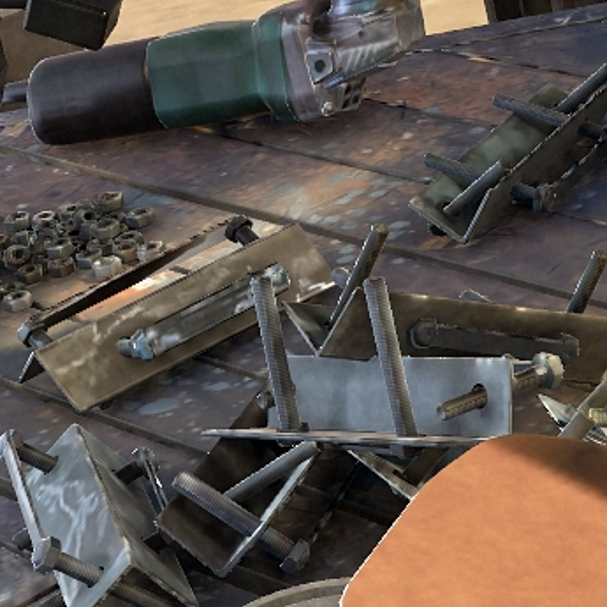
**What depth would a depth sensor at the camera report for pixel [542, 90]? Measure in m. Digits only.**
1.6

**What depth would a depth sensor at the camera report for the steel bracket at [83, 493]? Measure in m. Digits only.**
1.3

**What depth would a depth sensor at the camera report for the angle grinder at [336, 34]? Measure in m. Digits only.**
1.7

